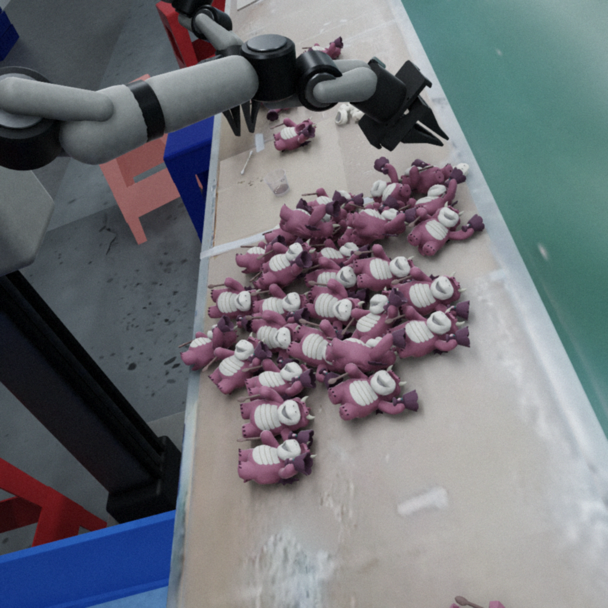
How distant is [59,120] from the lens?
733 mm

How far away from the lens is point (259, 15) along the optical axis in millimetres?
1868

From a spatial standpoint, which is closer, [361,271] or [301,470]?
[301,470]

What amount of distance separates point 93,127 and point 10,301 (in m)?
0.541

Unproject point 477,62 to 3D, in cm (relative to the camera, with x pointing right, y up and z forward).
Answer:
(29.9, 41.7, 125.8)

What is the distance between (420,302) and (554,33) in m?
0.669

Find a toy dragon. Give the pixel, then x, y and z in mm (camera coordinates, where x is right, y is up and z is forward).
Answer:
(291, 383), at (-14, -90, 824)

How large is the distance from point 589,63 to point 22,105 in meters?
0.841

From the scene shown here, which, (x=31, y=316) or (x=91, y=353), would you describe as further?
(x=91, y=353)

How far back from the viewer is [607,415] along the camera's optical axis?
26.52 inches

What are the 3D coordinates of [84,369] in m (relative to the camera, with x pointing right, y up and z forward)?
(-0.399, -0.119, 1.327)

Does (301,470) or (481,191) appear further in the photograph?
(481,191)

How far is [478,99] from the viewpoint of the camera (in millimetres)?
1167

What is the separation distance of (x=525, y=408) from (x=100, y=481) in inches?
39.60

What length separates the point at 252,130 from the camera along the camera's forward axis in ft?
4.181

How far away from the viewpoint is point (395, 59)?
4.521ft

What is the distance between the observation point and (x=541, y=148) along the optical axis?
1.008 m

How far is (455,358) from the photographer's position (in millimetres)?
787
